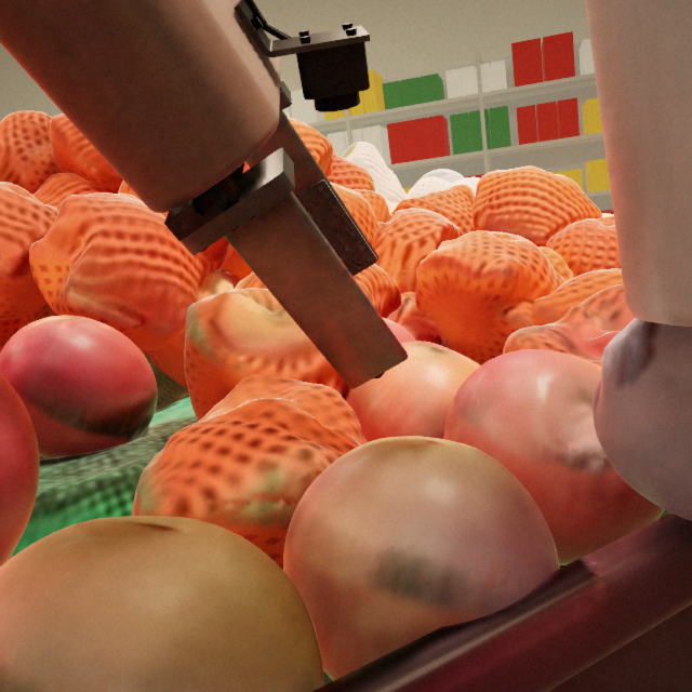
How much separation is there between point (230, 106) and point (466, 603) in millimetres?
141

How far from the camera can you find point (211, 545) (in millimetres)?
150

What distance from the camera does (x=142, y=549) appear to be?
0.141 metres

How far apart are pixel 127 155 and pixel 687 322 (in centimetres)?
14.5

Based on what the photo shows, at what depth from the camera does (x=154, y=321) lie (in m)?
0.394

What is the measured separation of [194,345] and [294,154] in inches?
3.91

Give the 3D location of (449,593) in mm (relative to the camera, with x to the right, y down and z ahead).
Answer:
(25, 59, 154)

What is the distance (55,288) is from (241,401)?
7.02 inches

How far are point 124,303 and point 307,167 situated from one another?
150 millimetres

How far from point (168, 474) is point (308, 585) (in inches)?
2.93

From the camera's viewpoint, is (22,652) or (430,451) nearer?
(22,652)

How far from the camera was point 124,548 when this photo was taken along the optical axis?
140 mm

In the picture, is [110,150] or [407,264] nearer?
[110,150]

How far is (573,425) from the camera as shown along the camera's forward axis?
21.8 cm

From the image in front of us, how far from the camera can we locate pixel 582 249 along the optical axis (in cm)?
50.2

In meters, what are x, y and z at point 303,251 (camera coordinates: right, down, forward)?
(-0.014, -0.032, 0.219)

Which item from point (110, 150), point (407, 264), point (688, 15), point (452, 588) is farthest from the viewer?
point (407, 264)

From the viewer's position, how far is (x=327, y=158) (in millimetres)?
537

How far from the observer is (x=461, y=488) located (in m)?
0.169

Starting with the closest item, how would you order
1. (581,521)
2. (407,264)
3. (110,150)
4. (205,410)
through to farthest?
(110,150)
(581,521)
(205,410)
(407,264)

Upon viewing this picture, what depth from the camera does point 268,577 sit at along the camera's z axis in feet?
0.504

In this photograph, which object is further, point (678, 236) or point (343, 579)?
point (343, 579)

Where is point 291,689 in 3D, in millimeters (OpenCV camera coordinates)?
(-12, 73, 138)
